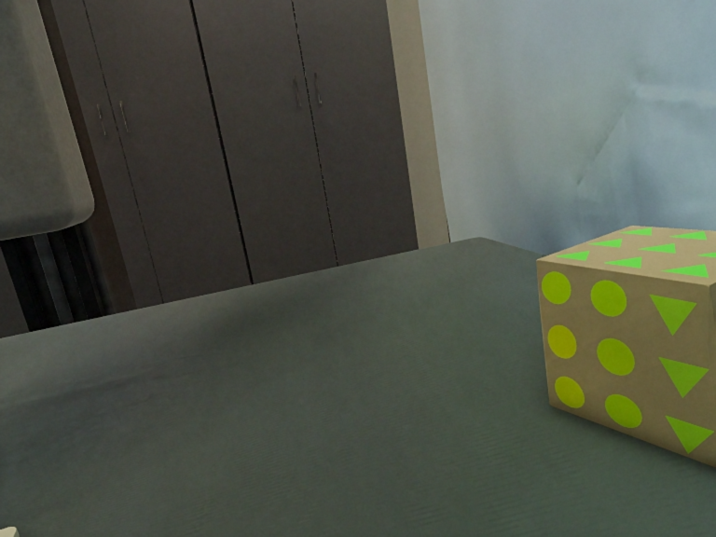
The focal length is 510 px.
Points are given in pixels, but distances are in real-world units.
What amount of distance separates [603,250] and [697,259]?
0.03m

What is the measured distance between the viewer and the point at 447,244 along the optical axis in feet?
1.56

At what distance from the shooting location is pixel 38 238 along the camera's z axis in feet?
1.91

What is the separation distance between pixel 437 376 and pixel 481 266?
17.8 cm

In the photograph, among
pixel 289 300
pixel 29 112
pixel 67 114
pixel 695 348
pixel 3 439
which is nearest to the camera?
pixel 695 348

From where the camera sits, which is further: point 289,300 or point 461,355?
point 289,300

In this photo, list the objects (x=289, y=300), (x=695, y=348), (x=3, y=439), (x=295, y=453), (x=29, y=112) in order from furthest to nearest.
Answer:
(x=29, y=112) > (x=289, y=300) > (x=3, y=439) > (x=295, y=453) > (x=695, y=348)

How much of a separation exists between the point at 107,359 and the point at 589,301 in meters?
0.28

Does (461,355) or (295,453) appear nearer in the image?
(295,453)

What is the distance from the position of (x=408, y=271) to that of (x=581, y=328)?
0.24 meters

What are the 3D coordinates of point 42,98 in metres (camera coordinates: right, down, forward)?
(-0.292, -0.157, 0.469)

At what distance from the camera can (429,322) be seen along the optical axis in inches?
11.49

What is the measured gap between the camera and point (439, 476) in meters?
0.16

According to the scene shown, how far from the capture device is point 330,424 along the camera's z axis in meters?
0.20

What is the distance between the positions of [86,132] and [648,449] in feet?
2.33

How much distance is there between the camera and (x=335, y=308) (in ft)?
1.13

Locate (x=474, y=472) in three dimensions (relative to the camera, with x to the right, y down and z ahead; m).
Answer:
(0.037, 0.065, 0.161)

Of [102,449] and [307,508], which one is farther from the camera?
[102,449]

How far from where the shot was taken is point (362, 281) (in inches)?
15.72

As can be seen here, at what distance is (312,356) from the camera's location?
0.887 ft

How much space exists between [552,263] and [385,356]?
0.353ft

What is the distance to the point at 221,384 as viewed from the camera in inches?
10.01

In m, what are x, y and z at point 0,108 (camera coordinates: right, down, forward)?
(-0.316, -0.141, 0.448)
